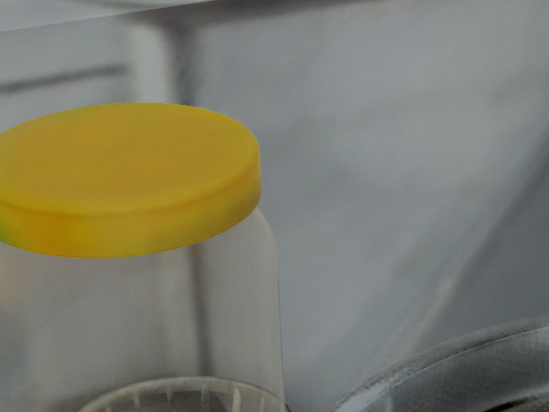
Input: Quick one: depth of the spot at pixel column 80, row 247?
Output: The spot at pixel column 80, row 247 sits about 33.8 inches away.
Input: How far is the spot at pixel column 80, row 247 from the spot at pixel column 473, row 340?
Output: Approximately 6.9 inches.
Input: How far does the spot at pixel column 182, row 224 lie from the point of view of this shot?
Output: Around 34.0 inches.
